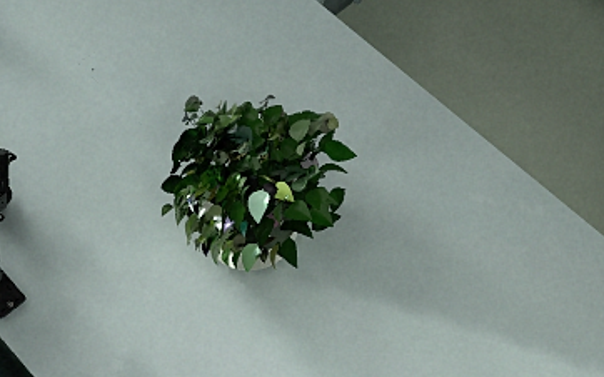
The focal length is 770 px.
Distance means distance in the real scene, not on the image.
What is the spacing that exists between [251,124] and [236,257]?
295mm

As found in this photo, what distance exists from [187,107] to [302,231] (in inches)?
15.21

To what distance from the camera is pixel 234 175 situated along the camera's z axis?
5.433 ft

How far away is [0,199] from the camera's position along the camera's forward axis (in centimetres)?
170.4

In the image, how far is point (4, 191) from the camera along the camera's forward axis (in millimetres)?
1757

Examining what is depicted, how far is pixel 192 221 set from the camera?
167.0 cm

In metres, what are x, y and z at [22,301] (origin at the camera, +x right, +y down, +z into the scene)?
(-0.624, 0.249, 1.764)

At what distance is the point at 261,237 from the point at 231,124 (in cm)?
25.6

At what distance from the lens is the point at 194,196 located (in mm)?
1618

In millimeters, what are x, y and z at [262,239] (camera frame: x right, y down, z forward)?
(-86, 110, 1688)

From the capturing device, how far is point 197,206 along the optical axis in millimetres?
1647

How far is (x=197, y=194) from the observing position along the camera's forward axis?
162.4 centimetres

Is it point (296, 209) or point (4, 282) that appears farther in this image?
point (4, 282)

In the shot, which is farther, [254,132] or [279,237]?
[279,237]

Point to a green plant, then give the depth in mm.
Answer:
[236, 207], 1611 mm

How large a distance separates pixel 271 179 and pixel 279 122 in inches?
4.88

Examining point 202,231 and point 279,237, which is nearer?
point 202,231

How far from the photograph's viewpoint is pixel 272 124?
1684 millimetres
